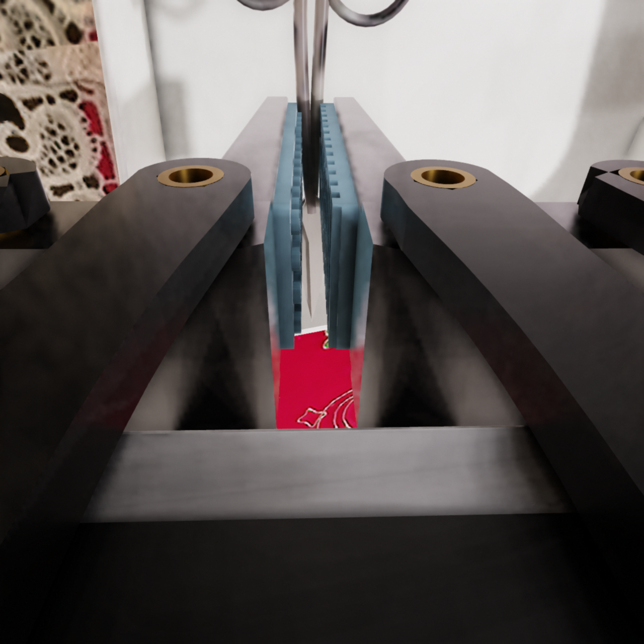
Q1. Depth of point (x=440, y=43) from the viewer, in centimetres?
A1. 14.5

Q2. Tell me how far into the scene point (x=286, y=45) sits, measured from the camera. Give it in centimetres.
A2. 13.5

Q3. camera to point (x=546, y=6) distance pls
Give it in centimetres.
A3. 14.5

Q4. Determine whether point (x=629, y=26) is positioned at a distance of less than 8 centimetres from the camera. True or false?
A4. false

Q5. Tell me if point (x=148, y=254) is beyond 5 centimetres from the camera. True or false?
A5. false

